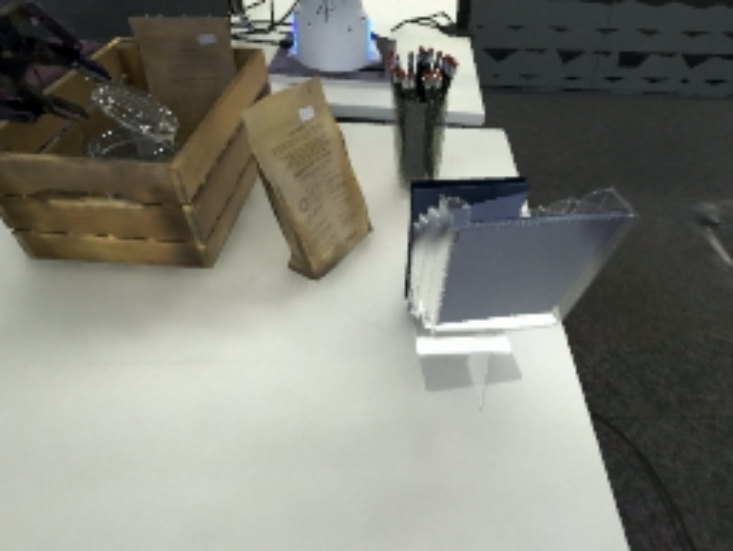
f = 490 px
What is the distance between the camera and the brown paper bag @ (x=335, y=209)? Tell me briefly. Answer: Roughly 24.3 inches.
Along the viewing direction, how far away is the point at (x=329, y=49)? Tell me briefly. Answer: About 38.8 inches from the camera.
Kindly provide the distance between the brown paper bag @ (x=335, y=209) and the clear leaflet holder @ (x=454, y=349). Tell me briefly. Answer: Just about 8.9 inches.
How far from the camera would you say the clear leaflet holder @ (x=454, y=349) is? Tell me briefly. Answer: Depth: 20.7 inches.
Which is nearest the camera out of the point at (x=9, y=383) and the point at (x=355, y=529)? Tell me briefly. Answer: I'd say the point at (x=355, y=529).
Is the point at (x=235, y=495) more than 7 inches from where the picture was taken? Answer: Yep.
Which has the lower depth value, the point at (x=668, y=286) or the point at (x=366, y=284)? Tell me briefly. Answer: That would be the point at (x=366, y=284).
